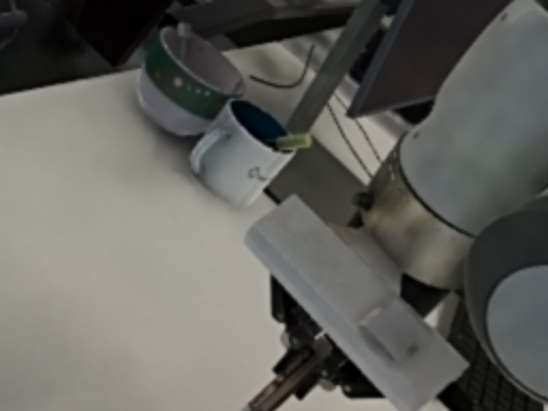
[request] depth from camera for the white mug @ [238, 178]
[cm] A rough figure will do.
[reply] ~111 centimeters
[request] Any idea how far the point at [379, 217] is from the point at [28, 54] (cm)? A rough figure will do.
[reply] ~205 centimeters
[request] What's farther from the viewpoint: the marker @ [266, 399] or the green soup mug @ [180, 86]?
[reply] the green soup mug
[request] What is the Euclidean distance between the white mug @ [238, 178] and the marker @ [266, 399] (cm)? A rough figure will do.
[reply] ~46 centimeters
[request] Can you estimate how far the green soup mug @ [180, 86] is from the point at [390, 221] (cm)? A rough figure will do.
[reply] ~63 centimeters
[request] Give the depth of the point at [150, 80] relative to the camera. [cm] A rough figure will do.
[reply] ~114 centimeters
